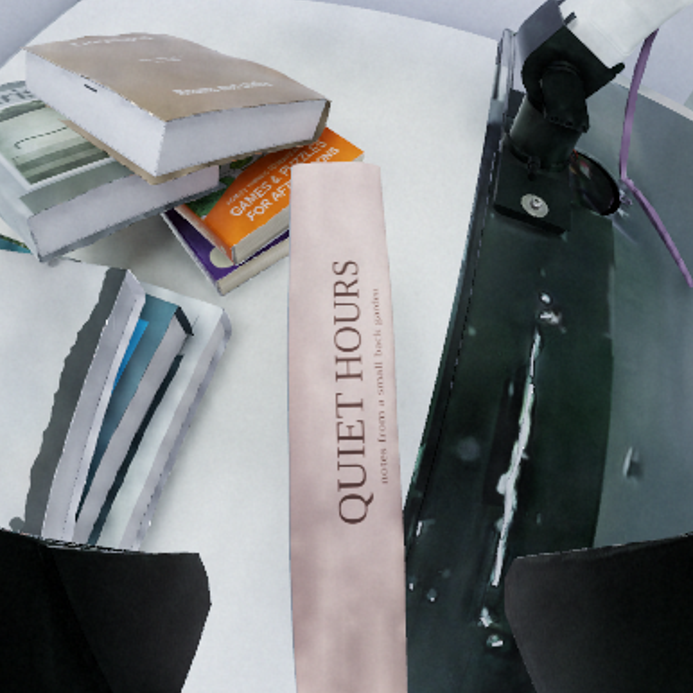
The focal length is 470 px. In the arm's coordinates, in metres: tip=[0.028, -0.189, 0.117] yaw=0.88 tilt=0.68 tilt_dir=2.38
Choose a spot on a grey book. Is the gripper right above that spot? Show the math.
Grey book: pixel (8, 137)
Going straight down, the gripper lands at: (340, 551)
Gap right in the image ~ -0.216 m
Gap up in the image ~ 0.222 m
Image right, in the arm's axes = (cos(yaw), sin(yaw)) = (cos(0.88), sin(0.88)) = (0.637, 0.771)
Image up, in the arm's axes = (-sin(yaw), cos(yaw)) = (-0.771, 0.637)
Move = gap right * image right + gap up * image up = -0.216 * (0.637, 0.771) + 0.222 * (-0.771, 0.637) = (-0.309, -0.025) m
New position = tip + move = (0.028, -0.189) + (-0.309, -0.025) = (-0.281, -0.214) m
Distance to move = sqrt((-0.309)**2 + (-0.025)**2) = 0.310 m
Lined up (within 0.02 m)? 0.310 >= 0.02, so no
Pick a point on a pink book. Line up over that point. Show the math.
Pink book: pixel (350, 255)
Going straight down, the gripper lands at: (340, 551)
Gap right in the image ~ 0.005 m
Gap up in the image ~ 0.109 m
Image right, in the arm's axes = (cos(yaw), sin(yaw)) = (cos(0.88), sin(0.88)) = (0.637, 0.771)
Image up, in the arm's axes = (-sin(yaw), cos(yaw)) = (-0.771, 0.637)
Move = gap right * image right + gap up * image up = 0.005 * (0.637, 0.771) + 0.109 * (-0.771, 0.637) = (-0.081, 0.073) m
New position = tip + move = (0.028, -0.189) + (-0.081, 0.073) = (-0.053, -0.116) m
Distance to move = sqrt((-0.081)**2 + 0.073**2) = 0.109 m
Lined up already (within 0.02 m)? 0.109 >= 0.02, so no
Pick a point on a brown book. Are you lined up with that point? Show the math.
Brown book: pixel (210, 94)
Going straight down, the gripper lands at: (340, 551)
Gap right in the image ~ -0.078 m
Gap up in the image ~ 0.243 m
Image right, in the arm's axes = (cos(yaw), sin(yaw)) = (cos(0.88), sin(0.88)) = (0.637, 0.771)
Image up, in the arm's axes = (-sin(yaw), cos(yaw)) = (-0.771, 0.637)
Move = gap right * image right + gap up * image up = -0.078 * (0.637, 0.771) + 0.243 * (-0.771, 0.637) = (-0.237, 0.095) m
New position = tip + move = (0.028, -0.189) + (-0.237, 0.095) = (-0.209, -0.094) m
Distance to move = sqrt((-0.237)**2 + 0.095**2) = 0.255 m
Lined up (within 0.02 m)? 0.255 >= 0.02, so no
